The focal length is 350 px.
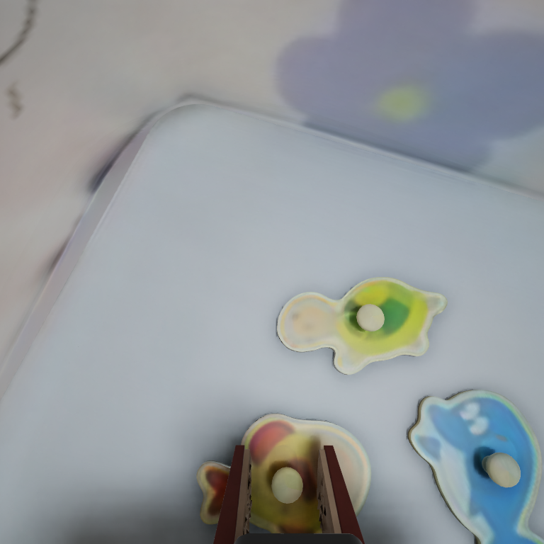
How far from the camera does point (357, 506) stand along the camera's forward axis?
0.143 metres

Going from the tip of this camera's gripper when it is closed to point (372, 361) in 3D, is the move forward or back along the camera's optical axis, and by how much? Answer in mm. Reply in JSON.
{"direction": "forward", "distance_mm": 23}

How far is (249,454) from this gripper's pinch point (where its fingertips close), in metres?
0.017

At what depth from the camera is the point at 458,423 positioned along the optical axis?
0.500ft

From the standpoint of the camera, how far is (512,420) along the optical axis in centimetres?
15.3

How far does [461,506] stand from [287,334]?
0.098 metres

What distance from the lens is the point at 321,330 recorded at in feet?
0.540

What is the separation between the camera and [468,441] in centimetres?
15.0

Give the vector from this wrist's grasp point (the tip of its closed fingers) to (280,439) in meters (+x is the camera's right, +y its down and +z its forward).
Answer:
(-0.001, -0.007, 0.013)

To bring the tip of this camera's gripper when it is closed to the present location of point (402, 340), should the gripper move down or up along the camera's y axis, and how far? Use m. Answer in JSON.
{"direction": "up", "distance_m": 0.047}

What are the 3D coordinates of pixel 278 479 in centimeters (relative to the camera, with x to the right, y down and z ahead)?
(0.2, 8.0, 13.6)

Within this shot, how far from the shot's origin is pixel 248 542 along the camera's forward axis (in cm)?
6.1

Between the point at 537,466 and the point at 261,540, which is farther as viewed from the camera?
the point at 537,466

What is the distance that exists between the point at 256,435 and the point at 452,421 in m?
0.085

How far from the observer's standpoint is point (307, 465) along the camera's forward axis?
14.7cm

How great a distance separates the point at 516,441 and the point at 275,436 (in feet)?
0.338

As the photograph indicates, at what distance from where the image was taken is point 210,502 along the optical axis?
0.143 meters

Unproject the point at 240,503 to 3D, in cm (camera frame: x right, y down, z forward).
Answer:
(-1.0, 7.3, 11.1)

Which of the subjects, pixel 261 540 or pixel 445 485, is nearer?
pixel 261 540

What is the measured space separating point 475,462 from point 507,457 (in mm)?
14

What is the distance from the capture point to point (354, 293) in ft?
0.558

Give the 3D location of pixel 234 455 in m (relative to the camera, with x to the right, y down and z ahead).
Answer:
(-0.014, 0.068, 0.130)

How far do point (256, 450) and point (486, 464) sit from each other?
3.66 inches
